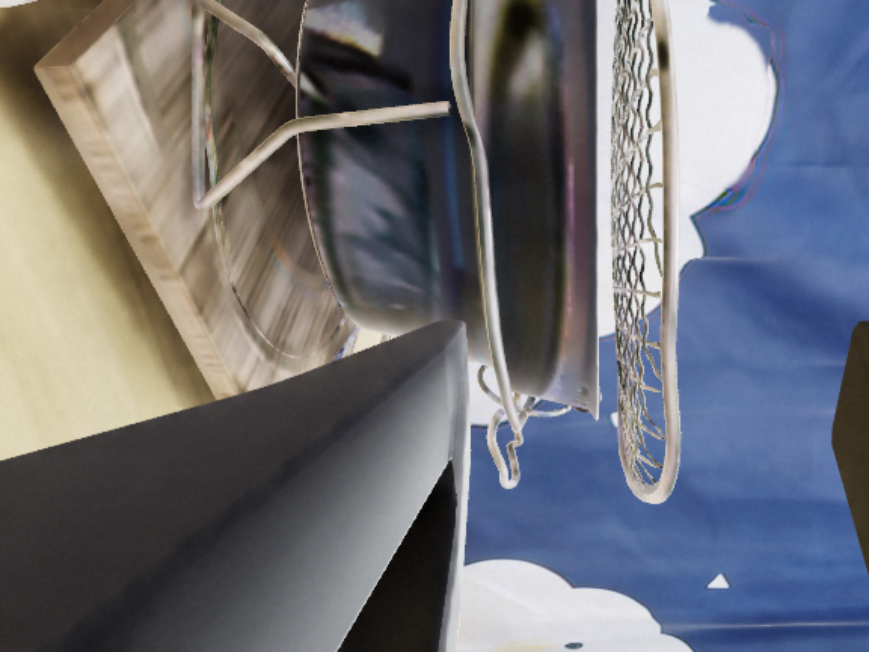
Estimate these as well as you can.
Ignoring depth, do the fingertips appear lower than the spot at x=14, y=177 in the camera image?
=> yes
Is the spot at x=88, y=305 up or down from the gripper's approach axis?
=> down
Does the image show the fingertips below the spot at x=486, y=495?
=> no
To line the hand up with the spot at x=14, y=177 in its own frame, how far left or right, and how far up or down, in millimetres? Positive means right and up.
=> [-156, -25]
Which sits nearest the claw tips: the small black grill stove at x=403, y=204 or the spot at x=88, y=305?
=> small black grill stove at x=403, y=204
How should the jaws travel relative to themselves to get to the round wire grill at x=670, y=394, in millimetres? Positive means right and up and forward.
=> [26, -82, 123]
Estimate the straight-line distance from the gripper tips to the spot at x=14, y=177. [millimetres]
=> 215
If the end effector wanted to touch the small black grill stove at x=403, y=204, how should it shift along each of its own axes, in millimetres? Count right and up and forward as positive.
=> [-56, -45, 180]
